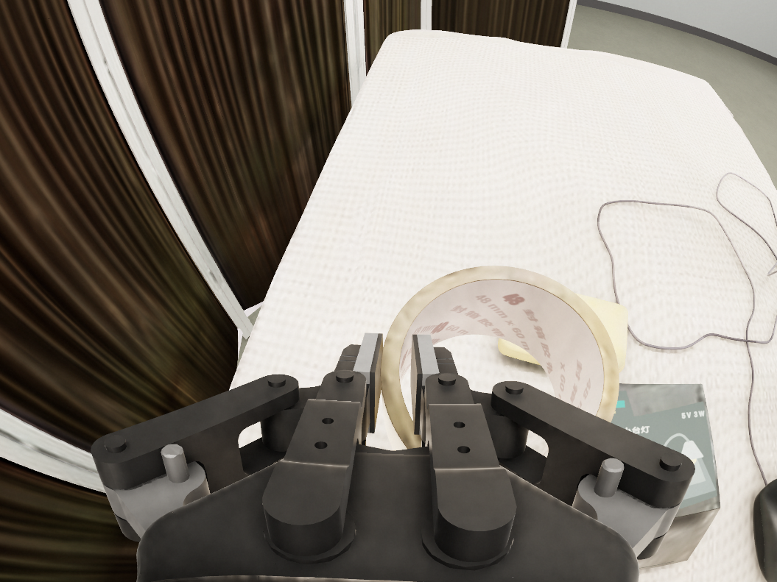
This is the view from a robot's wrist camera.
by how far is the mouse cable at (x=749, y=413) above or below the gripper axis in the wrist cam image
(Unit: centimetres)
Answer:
Estimate: 14.2 cm down.
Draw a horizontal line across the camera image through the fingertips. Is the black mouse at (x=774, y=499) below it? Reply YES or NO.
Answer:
YES.
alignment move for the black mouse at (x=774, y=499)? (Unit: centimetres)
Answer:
Move 33.0 cm right and 18.9 cm down.
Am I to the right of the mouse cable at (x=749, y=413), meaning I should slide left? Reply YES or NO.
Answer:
NO
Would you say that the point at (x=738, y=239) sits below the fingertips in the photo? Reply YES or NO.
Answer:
NO.
